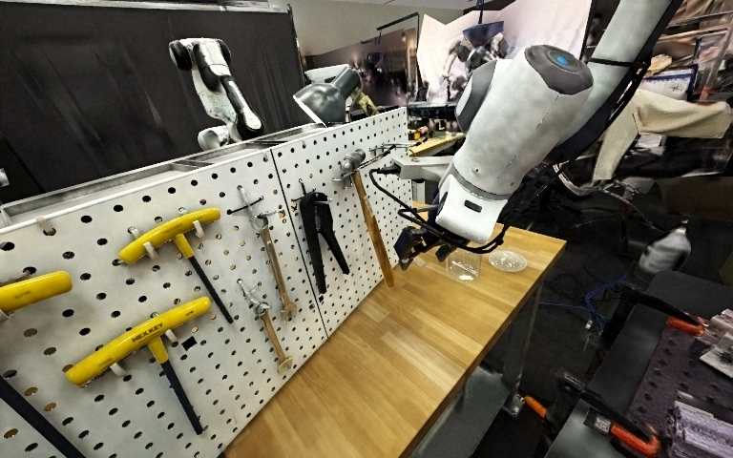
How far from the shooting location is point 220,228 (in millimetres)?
360

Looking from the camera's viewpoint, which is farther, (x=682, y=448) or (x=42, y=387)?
(x=682, y=448)

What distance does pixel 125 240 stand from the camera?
11.06 inches

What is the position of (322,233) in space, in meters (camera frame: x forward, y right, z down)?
(0.494, -0.082, 0.008)

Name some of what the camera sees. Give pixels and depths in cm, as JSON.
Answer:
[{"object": "large wrench", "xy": [268, 245], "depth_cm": 39.4}, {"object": "desk lamp", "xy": [323, 111], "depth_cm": 66.9}, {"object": "clear lid", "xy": [509, 263], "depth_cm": 69.5}, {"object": "hammer", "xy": [386, 266], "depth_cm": 59.3}]

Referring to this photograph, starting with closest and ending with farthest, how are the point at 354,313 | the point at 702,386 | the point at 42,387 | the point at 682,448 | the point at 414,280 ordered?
1. the point at 42,387
2. the point at 682,448
3. the point at 702,386
4. the point at 354,313
5. the point at 414,280

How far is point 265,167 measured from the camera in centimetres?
39.4

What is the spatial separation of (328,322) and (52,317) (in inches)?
16.05

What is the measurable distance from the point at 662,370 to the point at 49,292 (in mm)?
722

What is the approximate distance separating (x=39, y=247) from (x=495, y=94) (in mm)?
444

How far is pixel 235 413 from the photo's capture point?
42.7 cm

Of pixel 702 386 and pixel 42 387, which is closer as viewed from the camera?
pixel 42 387

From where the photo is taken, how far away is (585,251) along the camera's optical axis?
6.088 feet

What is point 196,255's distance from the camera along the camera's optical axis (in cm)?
34.1

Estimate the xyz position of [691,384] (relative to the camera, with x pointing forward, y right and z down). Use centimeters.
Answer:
(36.8, 44.4, 21.2)

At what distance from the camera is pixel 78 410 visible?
0.273m

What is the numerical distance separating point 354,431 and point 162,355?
0.298 meters

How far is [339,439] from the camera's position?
0.415m
